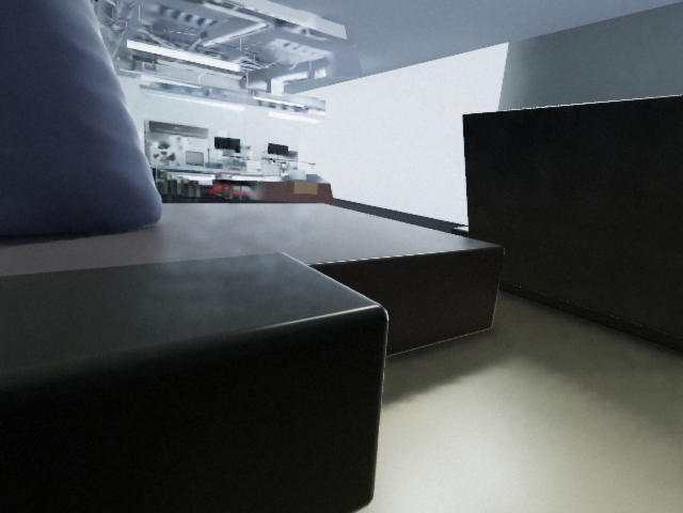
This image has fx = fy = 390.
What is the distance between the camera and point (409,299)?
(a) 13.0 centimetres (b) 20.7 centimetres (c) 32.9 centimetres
c

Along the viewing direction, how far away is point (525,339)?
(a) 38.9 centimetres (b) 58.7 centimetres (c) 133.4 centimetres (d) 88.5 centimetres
a

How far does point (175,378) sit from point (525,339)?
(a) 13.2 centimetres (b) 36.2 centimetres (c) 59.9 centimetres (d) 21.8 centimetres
b

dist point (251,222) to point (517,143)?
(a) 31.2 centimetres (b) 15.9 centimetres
a

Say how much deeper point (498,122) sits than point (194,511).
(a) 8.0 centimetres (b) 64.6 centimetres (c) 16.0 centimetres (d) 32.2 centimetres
d

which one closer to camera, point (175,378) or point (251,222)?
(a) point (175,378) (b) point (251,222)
a

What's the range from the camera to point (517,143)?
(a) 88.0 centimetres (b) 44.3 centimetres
b

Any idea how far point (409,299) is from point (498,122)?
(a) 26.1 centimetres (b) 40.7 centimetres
a

